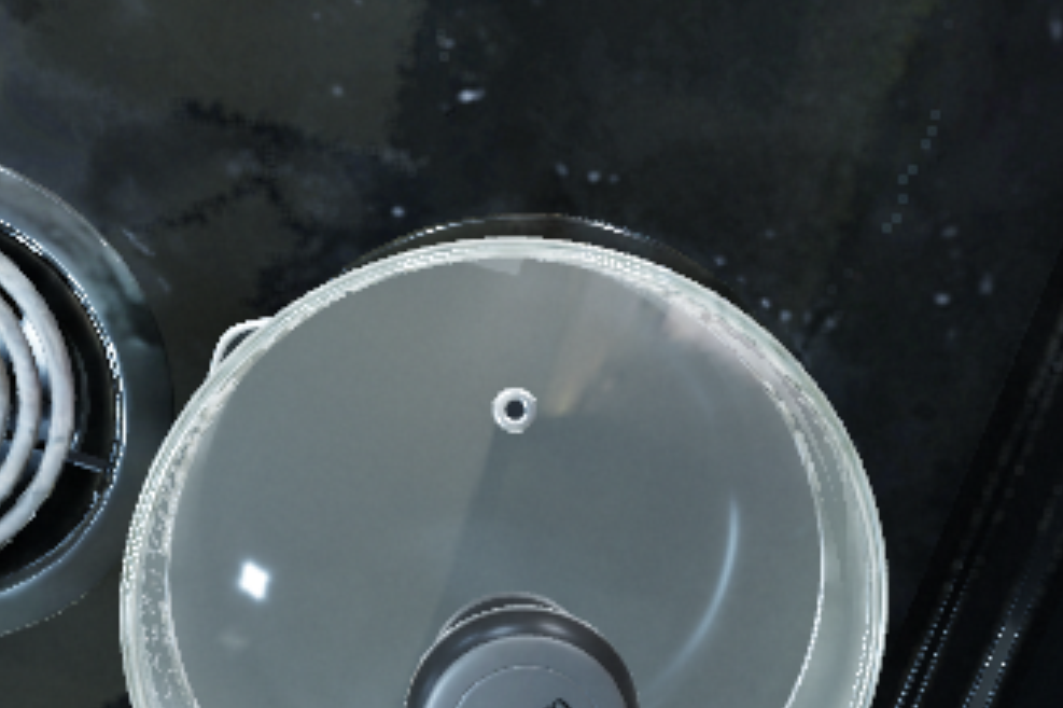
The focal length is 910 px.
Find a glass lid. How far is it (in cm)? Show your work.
Position in the image: (583, 444)
Opposite edges: (120, 604), (888, 604)
Span in the image = 888 - 120 = 768 px
Actual span ~ 20.6 cm
Distance from the camera = focal length * actual span / span in the image = 910 * 20.6 / 768 = 24.4 cm
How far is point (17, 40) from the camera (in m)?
0.33
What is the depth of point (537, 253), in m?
0.23
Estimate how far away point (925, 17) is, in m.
0.32
